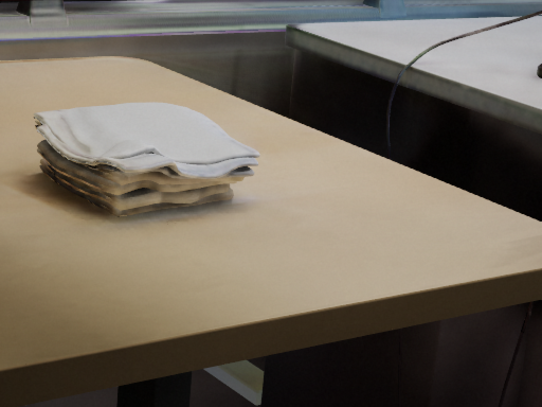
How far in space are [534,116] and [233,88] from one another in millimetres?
580

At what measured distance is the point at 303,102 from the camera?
2159 millimetres

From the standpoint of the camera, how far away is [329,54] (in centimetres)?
200.8

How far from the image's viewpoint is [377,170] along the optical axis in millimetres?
1519

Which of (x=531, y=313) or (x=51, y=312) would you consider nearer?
(x=51, y=312)

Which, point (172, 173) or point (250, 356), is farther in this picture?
point (172, 173)

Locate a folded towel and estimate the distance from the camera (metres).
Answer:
(76, 170), 1.300 metres

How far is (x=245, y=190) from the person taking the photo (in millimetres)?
1398

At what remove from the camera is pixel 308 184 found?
1438 millimetres

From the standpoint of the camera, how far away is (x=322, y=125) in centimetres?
212.6

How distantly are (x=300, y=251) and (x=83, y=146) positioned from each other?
23.7 centimetres

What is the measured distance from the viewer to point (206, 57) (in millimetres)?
2089

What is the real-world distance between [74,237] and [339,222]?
0.26 metres

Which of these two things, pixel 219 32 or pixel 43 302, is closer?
pixel 43 302

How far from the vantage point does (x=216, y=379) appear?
2.75 metres

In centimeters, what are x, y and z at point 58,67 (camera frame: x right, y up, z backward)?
(-28.6, 18.3, -187.9)

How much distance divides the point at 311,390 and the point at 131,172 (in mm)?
1039

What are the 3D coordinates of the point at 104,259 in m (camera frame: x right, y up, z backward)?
(-0.139, -0.046, -1.165)
